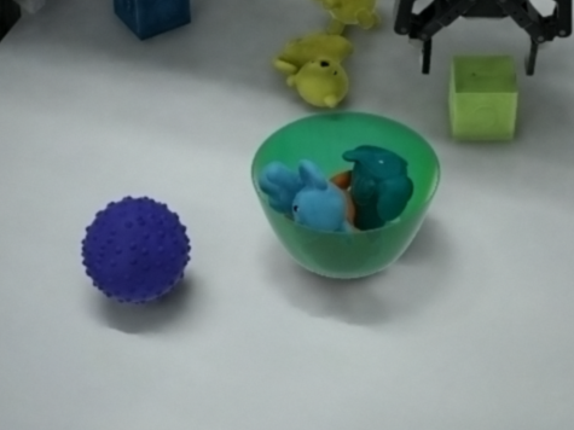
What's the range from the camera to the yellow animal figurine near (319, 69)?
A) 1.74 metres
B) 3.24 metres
A)
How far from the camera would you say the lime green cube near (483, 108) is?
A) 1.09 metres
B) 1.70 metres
B)
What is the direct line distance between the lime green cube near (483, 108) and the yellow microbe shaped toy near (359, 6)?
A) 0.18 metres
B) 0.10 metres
A)
